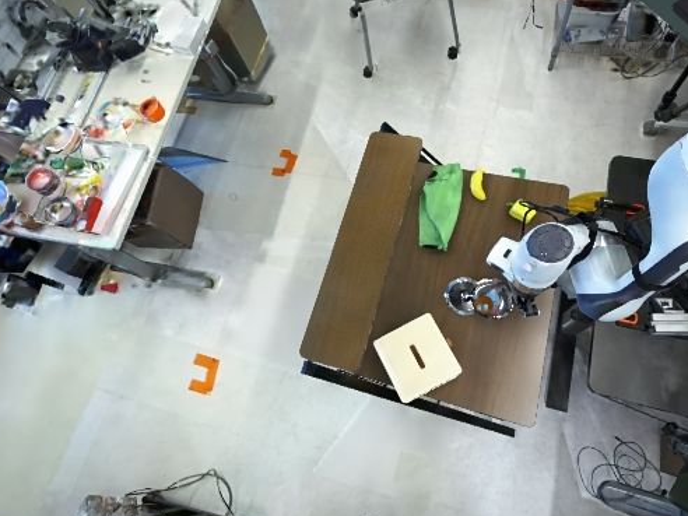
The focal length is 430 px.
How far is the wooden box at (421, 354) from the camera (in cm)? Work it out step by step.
Physical span ≈ 16.7 cm
Endpoints: (387, 372), (450, 341)
Span in the image = √((450 − 387)² + (372 − 341)²) = 70 px
Distance = focal length × physical span ÷ span in the image = 430 × 16.7 ÷ 70 = 102.6 cm
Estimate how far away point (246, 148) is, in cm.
230.6
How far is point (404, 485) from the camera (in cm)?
158.4
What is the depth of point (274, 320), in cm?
191.4
